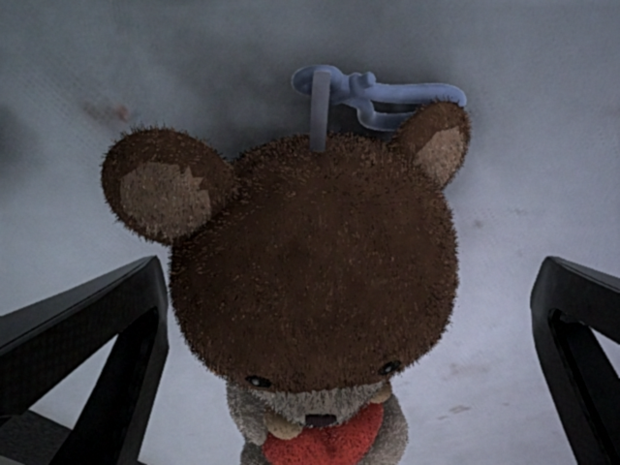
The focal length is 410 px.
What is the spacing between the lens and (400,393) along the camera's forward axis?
18.4 centimetres

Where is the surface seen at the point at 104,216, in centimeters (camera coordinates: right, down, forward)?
(-6.2, -0.5, 12.5)

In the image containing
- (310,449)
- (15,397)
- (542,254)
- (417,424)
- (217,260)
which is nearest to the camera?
(15,397)

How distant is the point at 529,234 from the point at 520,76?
0.052m

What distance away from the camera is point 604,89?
0.102 meters

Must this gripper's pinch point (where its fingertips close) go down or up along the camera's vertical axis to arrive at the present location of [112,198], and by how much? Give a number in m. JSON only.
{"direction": "up", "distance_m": 0.017}

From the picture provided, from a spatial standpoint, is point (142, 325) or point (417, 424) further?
point (417, 424)

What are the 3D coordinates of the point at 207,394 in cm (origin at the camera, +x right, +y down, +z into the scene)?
(-4.6, 7.2, 18.4)

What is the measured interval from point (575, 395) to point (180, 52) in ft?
0.365

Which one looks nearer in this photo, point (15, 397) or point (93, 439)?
point (15, 397)

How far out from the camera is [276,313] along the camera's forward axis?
0.229 feet

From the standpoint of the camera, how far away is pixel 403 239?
73 mm

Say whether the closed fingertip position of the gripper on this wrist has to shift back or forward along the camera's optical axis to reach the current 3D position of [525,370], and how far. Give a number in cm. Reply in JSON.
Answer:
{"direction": "forward", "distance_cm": 7.8}

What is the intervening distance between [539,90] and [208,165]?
8.5cm

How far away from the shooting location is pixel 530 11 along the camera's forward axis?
92 millimetres

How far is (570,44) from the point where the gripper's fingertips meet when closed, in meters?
0.076

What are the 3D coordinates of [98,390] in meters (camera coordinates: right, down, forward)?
(-0.041, 0.031, 0.080)

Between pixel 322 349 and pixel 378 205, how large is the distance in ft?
0.089

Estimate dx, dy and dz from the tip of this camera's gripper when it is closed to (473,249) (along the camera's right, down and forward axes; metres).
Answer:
(0.044, -0.006, 0.038)

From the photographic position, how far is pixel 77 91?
0.102m

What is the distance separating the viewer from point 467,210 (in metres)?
0.124

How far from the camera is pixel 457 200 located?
12.2 cm

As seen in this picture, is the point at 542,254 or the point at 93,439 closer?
the point at 93,439

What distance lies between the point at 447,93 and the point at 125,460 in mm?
94

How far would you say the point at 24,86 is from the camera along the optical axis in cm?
10.1

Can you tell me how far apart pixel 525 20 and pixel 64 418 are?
0.237 metres

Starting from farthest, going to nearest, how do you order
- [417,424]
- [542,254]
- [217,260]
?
[417,424]
[542,254]
[217,260]
